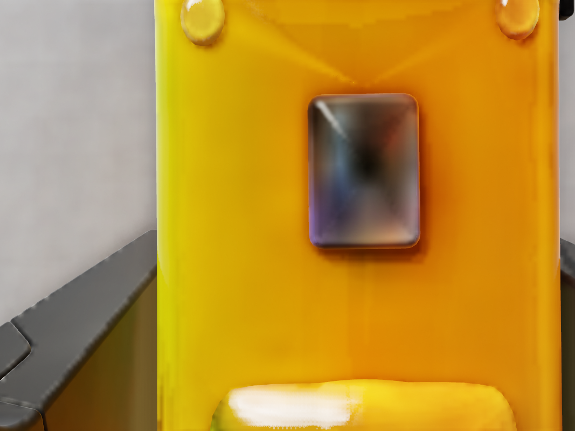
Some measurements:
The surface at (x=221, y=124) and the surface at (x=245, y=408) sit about 1.1 in from each other.
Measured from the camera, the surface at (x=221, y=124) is 3.2 in away.
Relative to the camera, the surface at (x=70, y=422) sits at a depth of 2.6 in.
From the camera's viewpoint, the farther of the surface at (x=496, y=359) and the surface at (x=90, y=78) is the surface at (x=90, y=78).
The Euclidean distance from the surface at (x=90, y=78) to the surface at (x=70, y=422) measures 3.3 in.
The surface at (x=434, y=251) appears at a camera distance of 3.2 in.
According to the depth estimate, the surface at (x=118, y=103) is 5.4 in from the camera.
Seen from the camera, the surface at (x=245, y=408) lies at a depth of 3.1 in.
